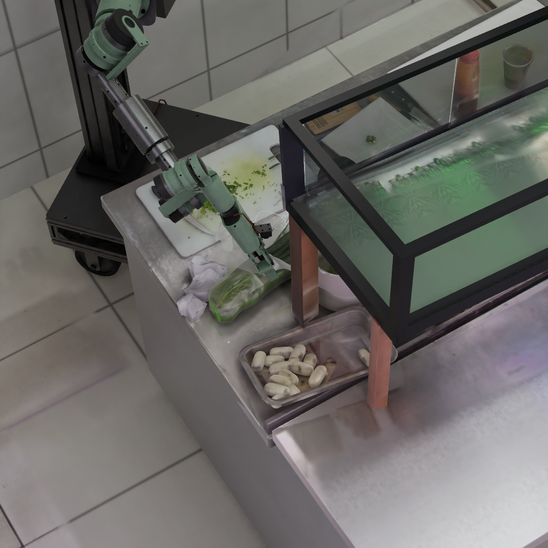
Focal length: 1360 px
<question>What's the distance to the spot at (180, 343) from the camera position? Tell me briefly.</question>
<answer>3.45 m or so.</answer>
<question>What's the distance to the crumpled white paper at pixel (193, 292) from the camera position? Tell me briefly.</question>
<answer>3.15 m or so.</answer>
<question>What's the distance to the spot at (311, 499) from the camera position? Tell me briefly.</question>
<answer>2.99 m or so.</answer>
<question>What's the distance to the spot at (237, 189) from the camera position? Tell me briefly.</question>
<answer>3.36 m or so.</answer>
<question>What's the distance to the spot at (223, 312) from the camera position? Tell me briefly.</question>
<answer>3.10 m or so.</answer>
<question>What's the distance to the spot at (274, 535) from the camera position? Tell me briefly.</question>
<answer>3.50 m or so.</answer>
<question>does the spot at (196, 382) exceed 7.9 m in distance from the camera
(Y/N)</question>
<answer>N</answer>
